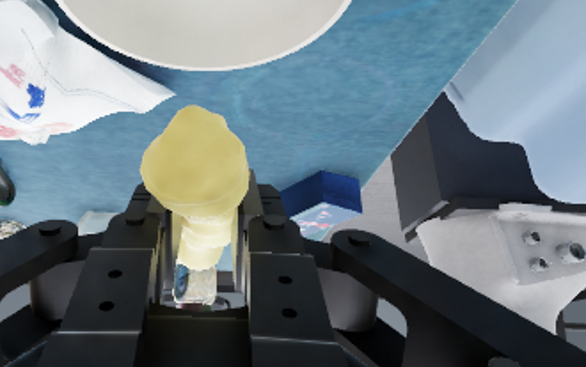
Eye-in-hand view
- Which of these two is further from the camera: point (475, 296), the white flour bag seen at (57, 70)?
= white flour bag seen at (57, 70)
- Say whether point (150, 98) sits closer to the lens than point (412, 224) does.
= Yes
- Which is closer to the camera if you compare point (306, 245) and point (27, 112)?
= point (306, 245)
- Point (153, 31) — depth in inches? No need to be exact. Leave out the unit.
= 8
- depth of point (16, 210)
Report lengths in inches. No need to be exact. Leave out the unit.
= 25
